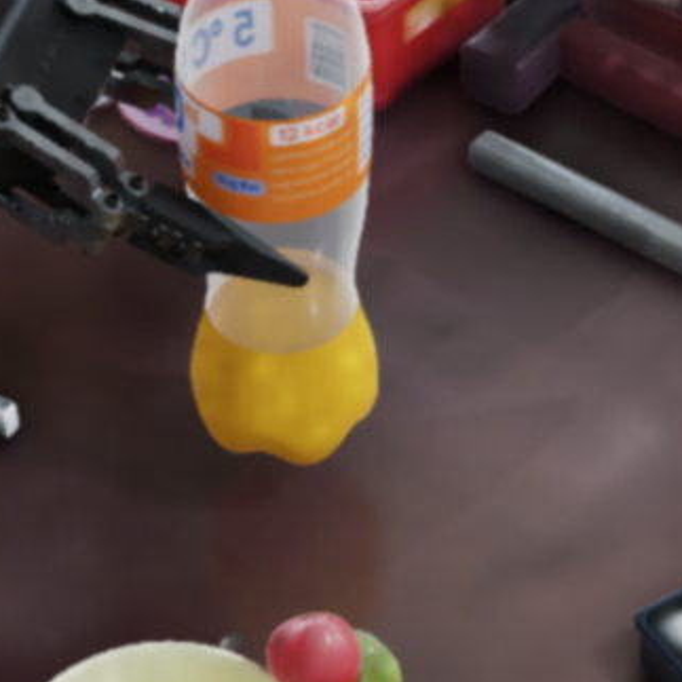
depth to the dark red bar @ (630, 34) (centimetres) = 152
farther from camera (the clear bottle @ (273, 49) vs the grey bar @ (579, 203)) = grey bar
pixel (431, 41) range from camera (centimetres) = 152
